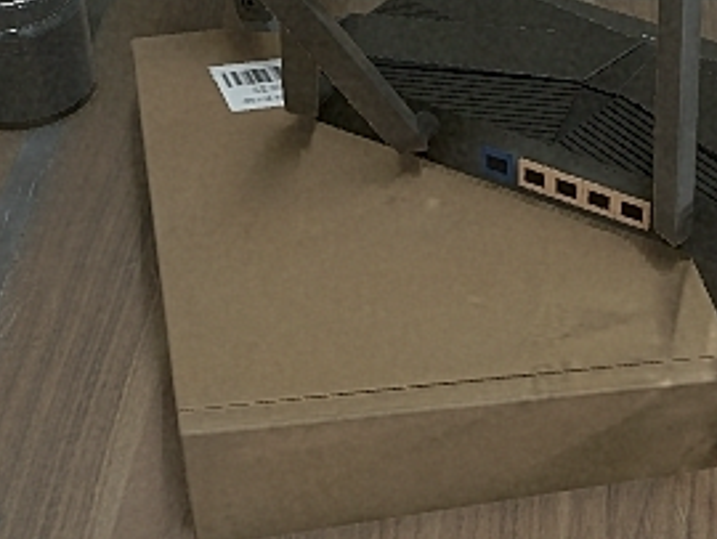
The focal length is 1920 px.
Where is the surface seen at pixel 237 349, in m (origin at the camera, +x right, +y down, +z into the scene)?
(-0.046, 0.030, 0.729)

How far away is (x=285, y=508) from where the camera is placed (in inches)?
28.42

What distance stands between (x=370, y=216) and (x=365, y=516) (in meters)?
0.132

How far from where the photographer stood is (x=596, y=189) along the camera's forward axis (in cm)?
76.8

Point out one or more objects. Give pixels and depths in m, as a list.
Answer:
- black router (593, 142): 0.769 m
- cardboard box (343, 365): 0.719 m

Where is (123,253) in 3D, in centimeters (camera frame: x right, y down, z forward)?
(-10.6, -0.7, 87.8)

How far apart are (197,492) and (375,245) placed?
0.132m

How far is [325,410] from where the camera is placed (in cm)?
70.0

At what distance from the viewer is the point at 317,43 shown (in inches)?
28.33

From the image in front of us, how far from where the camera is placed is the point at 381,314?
0.742m

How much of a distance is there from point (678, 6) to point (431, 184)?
6.65 inches

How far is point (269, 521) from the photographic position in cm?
72.5

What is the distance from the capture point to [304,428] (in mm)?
697

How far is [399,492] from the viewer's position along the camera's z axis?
2.381 ft
